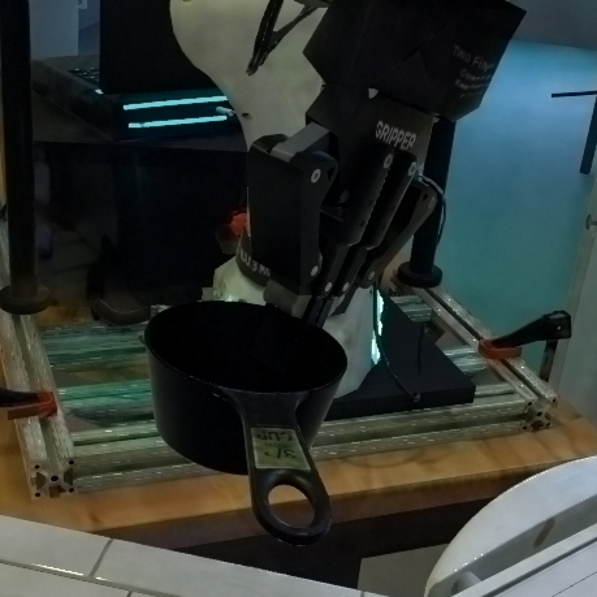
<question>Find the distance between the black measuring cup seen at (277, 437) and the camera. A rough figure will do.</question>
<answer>about 34 cm</answer>
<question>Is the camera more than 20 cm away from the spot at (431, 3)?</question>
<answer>yes</answer>
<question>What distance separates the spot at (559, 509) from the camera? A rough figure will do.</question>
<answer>about 35 cm</answer>
